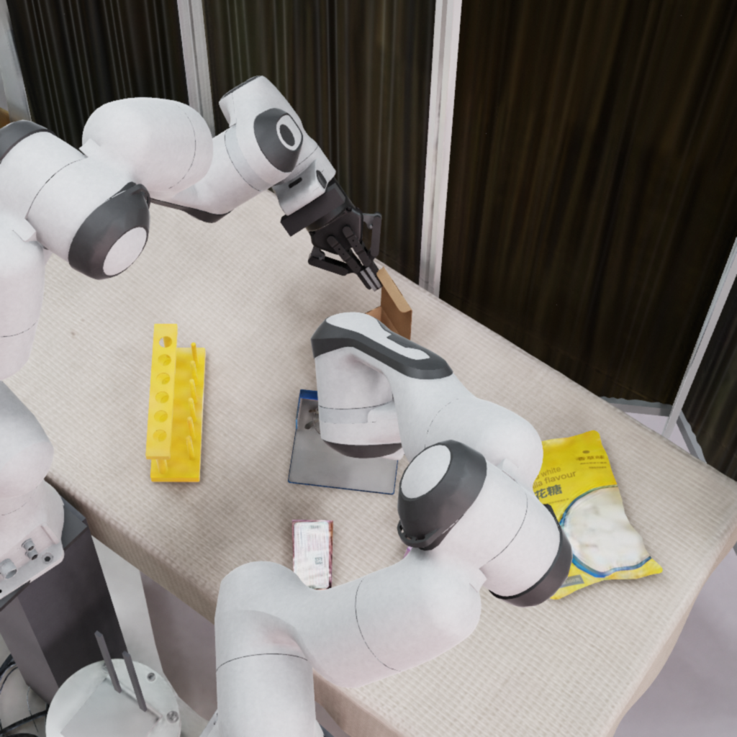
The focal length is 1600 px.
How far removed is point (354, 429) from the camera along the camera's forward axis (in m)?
2.020

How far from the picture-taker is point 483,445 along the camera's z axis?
68.50 inches

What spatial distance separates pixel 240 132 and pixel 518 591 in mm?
763

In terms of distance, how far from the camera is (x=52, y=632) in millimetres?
2456

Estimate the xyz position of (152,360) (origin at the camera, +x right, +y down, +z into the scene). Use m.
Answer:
(-0.313, -0.011, 2.319)

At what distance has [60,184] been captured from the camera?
1779 millimetres

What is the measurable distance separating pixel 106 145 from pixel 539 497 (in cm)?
82.7

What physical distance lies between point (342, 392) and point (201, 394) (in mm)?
419

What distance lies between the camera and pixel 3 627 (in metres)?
2.589

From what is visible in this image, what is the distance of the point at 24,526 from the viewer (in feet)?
7.136

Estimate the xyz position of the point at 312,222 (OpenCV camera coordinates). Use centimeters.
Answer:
(-7.8, -20.0, 220.4)

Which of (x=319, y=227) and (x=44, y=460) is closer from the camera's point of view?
(x=44, y=460)

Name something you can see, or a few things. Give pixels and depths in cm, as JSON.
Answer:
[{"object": "yellow rack", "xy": [178, 396], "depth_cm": 237.0}]

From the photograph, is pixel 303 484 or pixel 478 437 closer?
pixel 478 437

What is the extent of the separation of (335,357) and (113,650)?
95.3cm

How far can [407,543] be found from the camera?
167.0cm

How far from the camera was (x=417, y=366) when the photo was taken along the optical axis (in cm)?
187.6

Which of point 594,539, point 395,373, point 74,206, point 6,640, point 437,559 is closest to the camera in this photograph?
point 437,559
